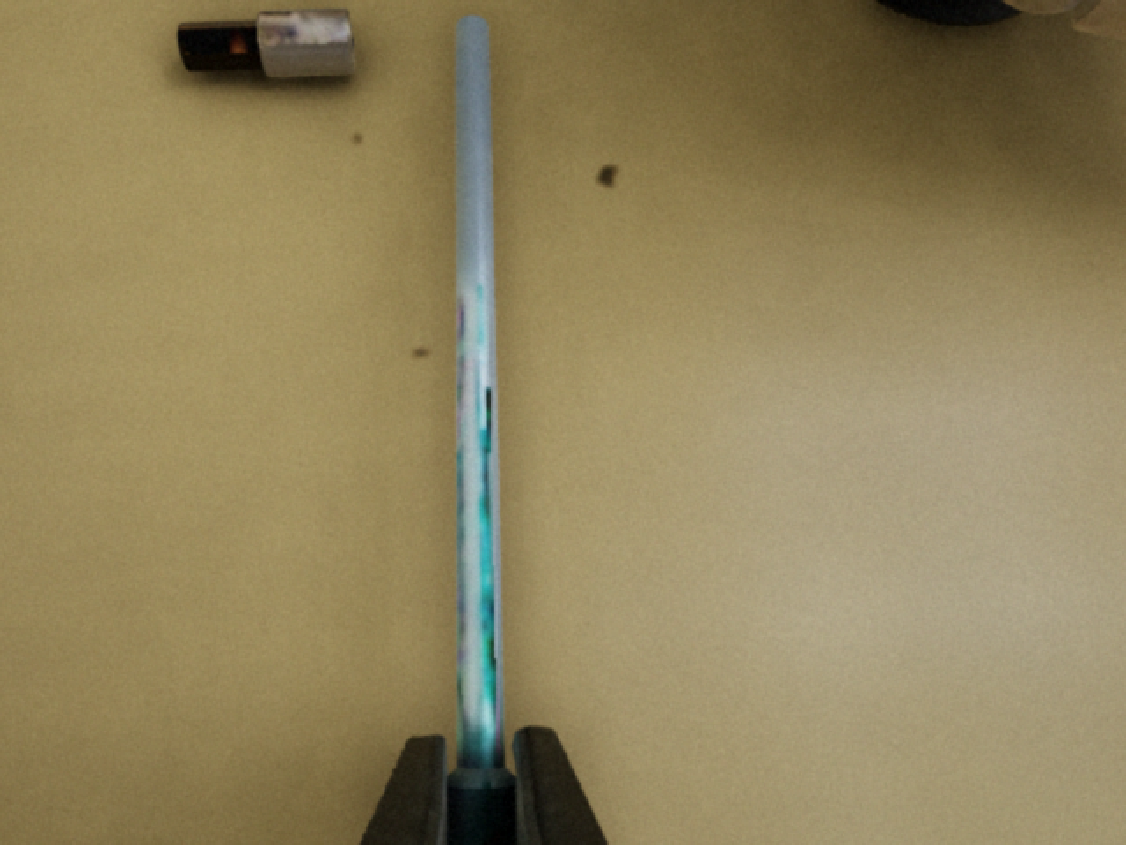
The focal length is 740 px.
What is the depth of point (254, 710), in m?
0.123
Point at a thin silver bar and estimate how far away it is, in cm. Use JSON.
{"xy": [479, 768], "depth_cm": 9.4}
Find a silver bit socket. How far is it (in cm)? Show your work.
Position in the image: (310, 44)
Opposite edges: (178, 47), (353, 40)
Size in pixels = sqrt((353 - 178)^2 + (47 - 40)^2) = 175 px
Physical size ≈ 3.5 cm
Distance = focal length * physical size / size in pixels = 740 * 3.5 / 175 = 14.8 cm
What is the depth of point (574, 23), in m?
0.168
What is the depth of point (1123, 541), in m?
0.139
